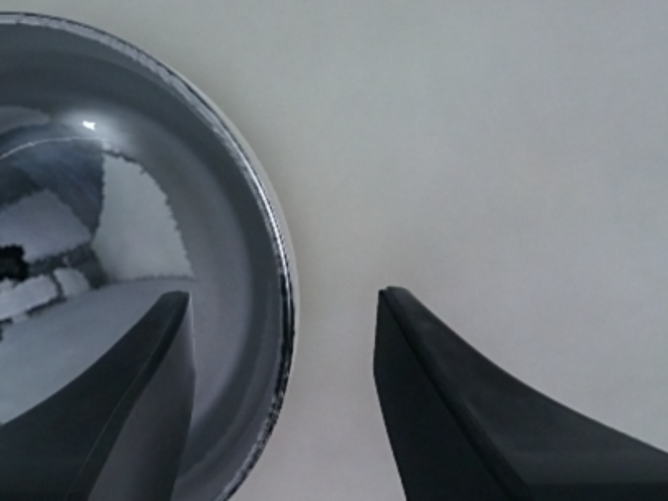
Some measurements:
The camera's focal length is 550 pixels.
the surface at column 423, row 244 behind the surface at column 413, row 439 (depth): 87 millimeters
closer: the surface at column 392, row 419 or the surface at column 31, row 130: The surface at column 392, row 419
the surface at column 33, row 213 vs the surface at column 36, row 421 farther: The surface at column 33, row 213
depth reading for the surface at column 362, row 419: 194 millimeters
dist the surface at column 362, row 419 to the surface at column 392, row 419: 86 millimeters
